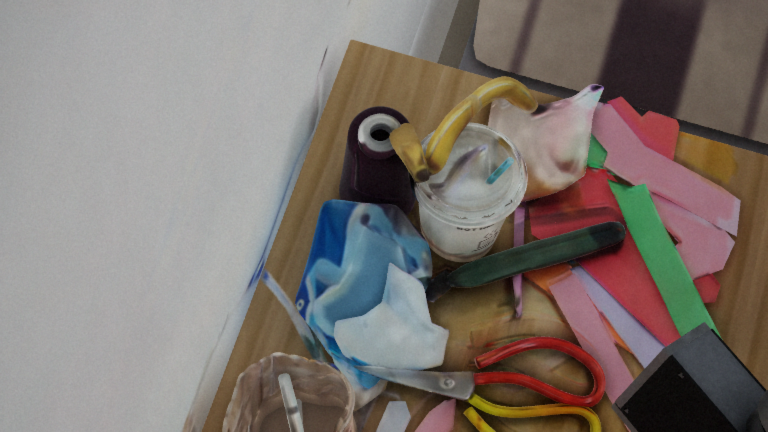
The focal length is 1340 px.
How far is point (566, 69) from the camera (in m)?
1.47
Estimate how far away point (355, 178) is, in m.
1.06
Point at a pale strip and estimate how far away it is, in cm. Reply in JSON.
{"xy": [389, 421], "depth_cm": 104.7}
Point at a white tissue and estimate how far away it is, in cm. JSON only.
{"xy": [409, 327], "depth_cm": 106.0}
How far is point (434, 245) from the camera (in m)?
1.10
